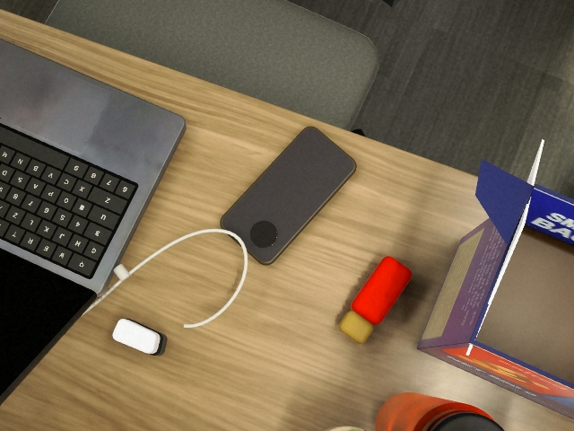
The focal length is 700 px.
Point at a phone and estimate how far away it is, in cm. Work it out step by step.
Location: (320, 163)
Opposite edges: (263, 172), (313, 218)
Size in pixels = √((313 − 263)² + (218 − 172)²) = 68 px
Physical size ≈ 7.5 cm
Distance = focal length × physical size ÷ size in pixels = 700 × 7.5 ÷ 68 = 77.2 cm
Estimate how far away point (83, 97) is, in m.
0.787
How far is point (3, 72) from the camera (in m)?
0.793
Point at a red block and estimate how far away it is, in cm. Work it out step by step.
Location: (376, 307)
Opposite edges: (348, 337), (400, 263)
Size in pixels = √((400 − 348)² + (337 − 263)²) = 90 px
Physical size ≈ 9.4 cm
Distance = focal length × physical size ÷ size in pixels = 700 × 9.4 ÷ 90 = 73.1 cm
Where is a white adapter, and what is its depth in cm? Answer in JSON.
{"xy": [142, 341], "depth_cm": 69.3}
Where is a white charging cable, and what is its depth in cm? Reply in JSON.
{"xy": [120, 268], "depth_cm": 75.0}
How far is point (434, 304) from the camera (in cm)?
75.1
